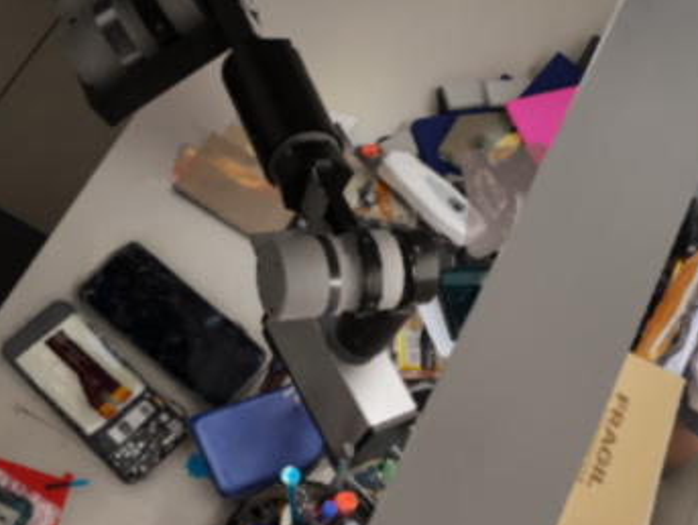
Input: How far from the camera would you say the black phone at column 180, row 310 is?
Output: 1.53 m
Input: Depth reading at the point at column 381, row 312?
Output: 1.27 m
Input: I want the one farther from the camera, the point at column 66, row 84 or the point at column 224, row 444.
Output: the point at column 66, row 84
Input: how far away is the point at column 656, row 436 from the camera in this shot
Output: 1.41 m
